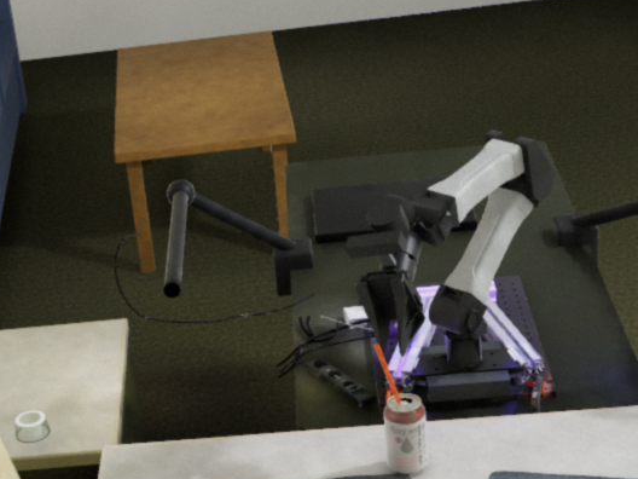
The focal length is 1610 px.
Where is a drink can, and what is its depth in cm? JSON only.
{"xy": [404, 416], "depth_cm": 252.6}
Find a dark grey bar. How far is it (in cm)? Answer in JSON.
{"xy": [367, 397], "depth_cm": 282.1}
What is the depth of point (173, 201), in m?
3.12
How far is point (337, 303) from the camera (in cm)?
317.4
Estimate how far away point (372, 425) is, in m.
2.77
